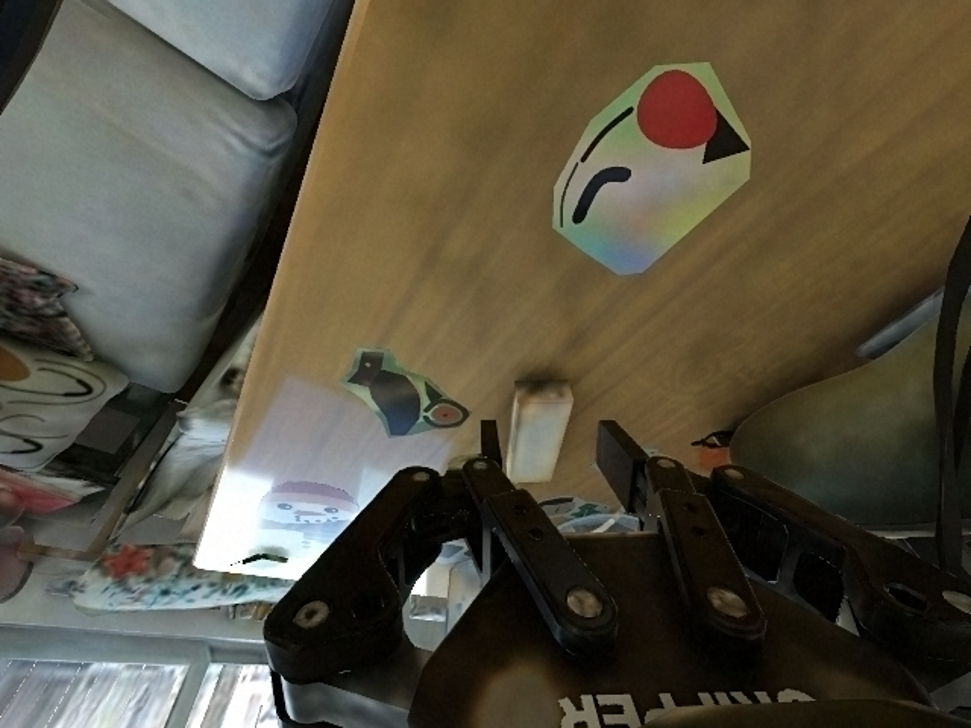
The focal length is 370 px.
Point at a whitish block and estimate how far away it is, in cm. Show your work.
Position in the image: (531, 442)
Edges: (509, 427), (564, 433)
Size in the image = √((564 - 509)² + (433 - 427)²) = 55 px
True size ≈ 2.8 cm
Distance from the camera = focal length · true size / size in the image = 370 · 2.8 / 55 = 18.8 cm
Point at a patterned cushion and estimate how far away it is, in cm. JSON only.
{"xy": [44, 326], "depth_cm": 71.1}
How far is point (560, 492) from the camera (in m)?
0.264
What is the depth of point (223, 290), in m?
0.746
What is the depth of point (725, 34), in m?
0.093
